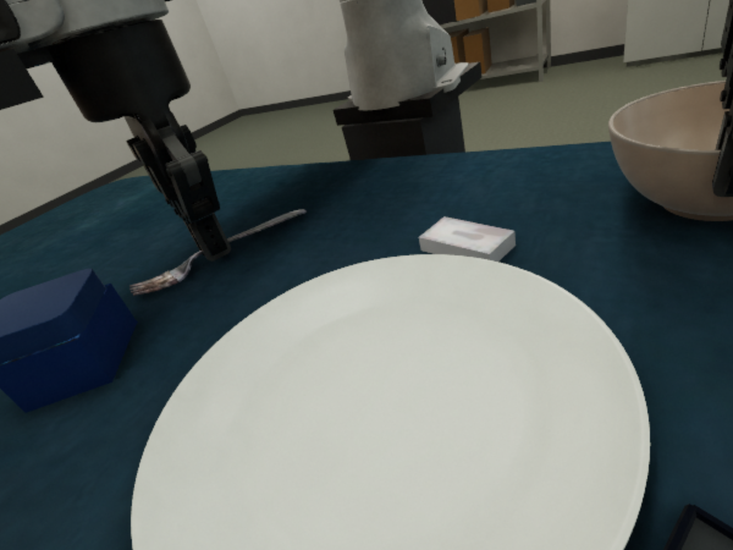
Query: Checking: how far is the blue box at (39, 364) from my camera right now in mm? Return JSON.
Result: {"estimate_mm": 251}
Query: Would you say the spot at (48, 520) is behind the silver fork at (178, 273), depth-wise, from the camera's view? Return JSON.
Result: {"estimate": false}
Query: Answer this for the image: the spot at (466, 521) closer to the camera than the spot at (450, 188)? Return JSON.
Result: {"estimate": true}
